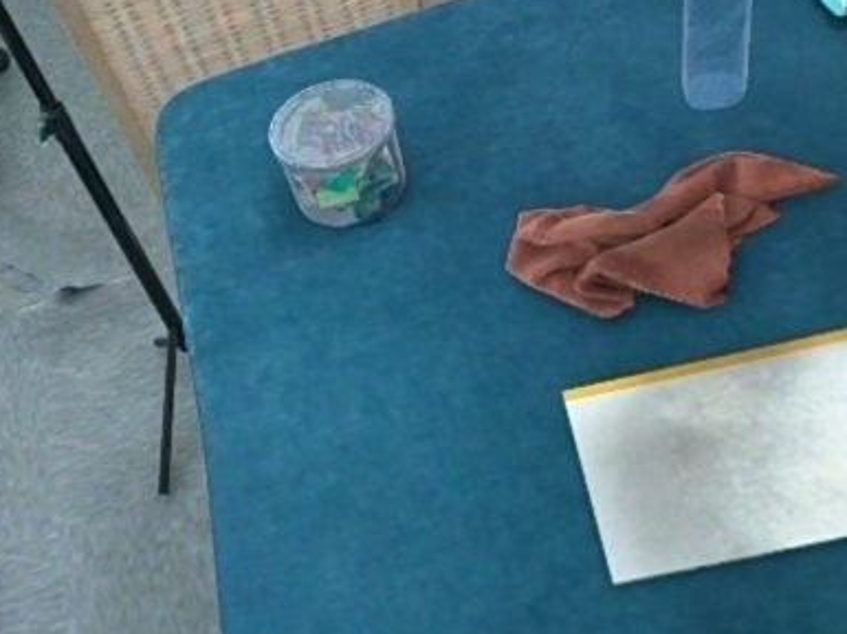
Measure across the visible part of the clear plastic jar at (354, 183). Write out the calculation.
Physical size ≈ 9.2 cm
Edge pixels: (298, 202), (404, 168)
Size in the image = √((404 − 298)² + (202 − 168)²) = 111 px
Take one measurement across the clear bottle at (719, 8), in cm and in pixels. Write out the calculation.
Physical size ≈ 4.8 cm
Edge pixels: (684, 8), (750, 9)
Size in the image = √((750 − 684)² + (9 − 8)²) = 66 px
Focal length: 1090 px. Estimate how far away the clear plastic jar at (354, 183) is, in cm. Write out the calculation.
Depth = focal length × physical size / size in the image = 1090 × 9.2 / 111 = 90.3 cm
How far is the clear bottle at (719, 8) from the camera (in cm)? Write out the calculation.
Depth = focal length × physical size / size in the image = 1090 × 4.8 / 66 = 79.3 cm
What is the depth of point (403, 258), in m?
0.87
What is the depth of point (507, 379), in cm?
77.9
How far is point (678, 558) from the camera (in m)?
0.67
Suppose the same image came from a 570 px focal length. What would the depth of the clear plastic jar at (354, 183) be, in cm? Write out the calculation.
Depth = focal length × physical size / size in the image = 570 × 9.2 / 111 = 47.2 cm
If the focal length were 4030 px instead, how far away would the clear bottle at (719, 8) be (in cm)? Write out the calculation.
Depth = focal length × physical size / size in the image = 4030 × 4.8 / 66 = 293.1 cm
